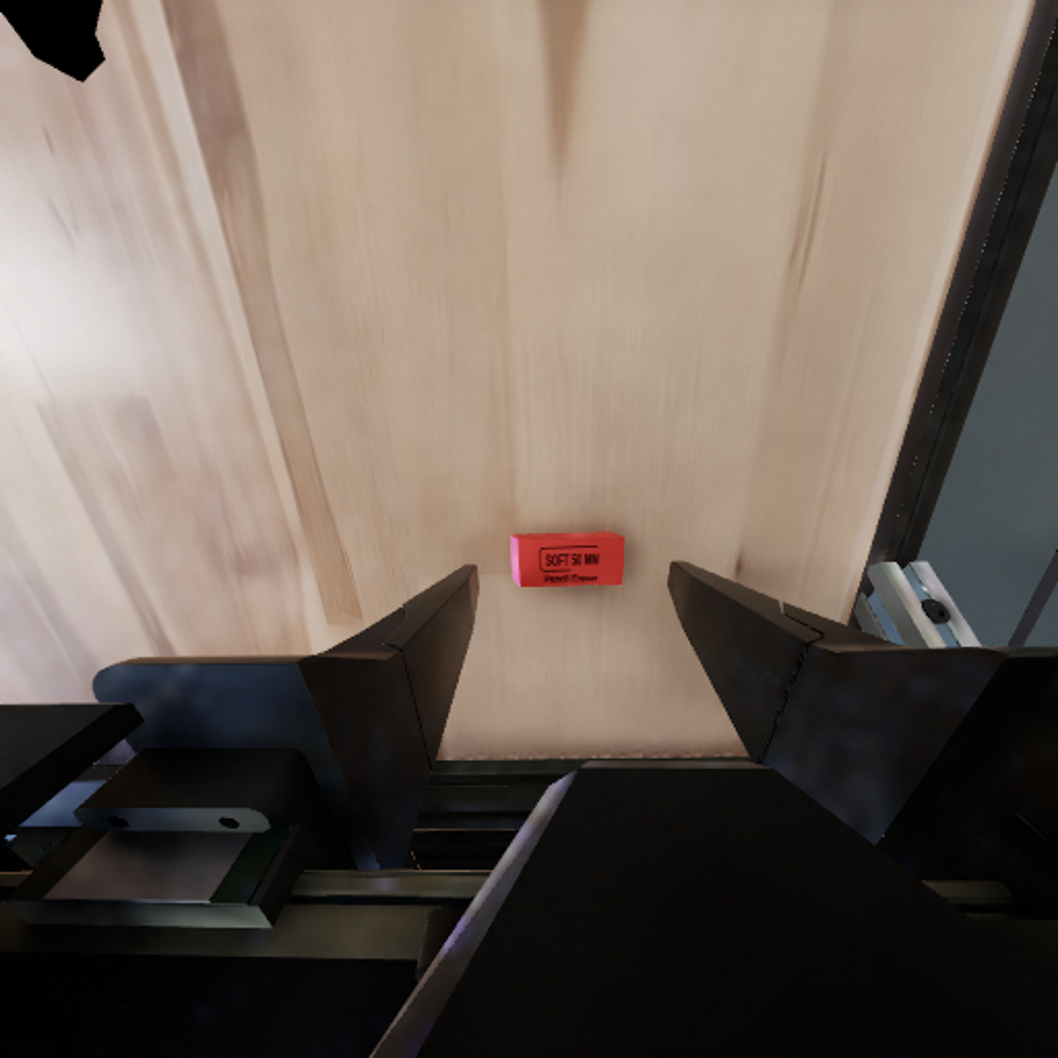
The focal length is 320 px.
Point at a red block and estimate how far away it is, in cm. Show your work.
Location: (596, 567)
Edge pixels: (512, 560), (623, 558)
Size in the image = √((623 − 512)² + (560 − 558)²) = 111 px
Real size ≈ 4.3 cm
Distance from the camera = focal length × real size / size in the image = 320 × 4.3 / 111 = 12.4 cm
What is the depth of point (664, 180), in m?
0.094
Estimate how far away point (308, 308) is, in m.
0.107
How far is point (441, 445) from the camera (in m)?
0.119
